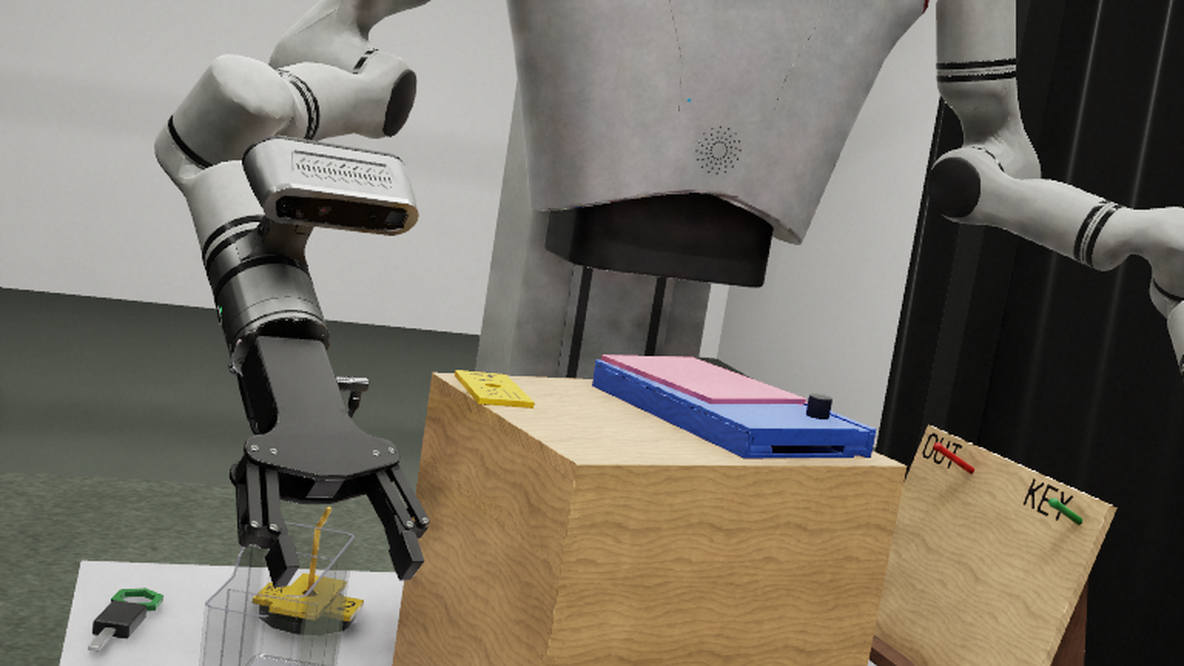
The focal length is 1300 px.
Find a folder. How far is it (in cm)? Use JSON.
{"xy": [759, 429], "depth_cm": 77.5}
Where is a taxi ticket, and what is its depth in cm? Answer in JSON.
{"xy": [474, 383], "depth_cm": 84.7}
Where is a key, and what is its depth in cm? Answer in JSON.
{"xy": [104, 626], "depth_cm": 90.0}
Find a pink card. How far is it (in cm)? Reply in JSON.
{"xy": [696, 372], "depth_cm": 90.7}
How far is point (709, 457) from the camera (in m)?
0.766
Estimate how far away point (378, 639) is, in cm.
97.1
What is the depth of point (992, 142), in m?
1.203
